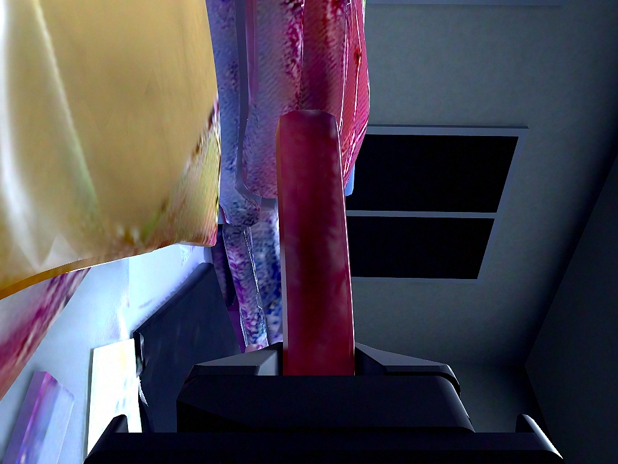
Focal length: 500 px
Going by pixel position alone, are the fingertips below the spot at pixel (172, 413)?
No
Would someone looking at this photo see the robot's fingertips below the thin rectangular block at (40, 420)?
No
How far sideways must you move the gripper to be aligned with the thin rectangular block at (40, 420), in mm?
Left by 147 millimeters
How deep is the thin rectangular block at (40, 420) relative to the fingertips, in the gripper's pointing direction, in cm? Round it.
5 centimeters
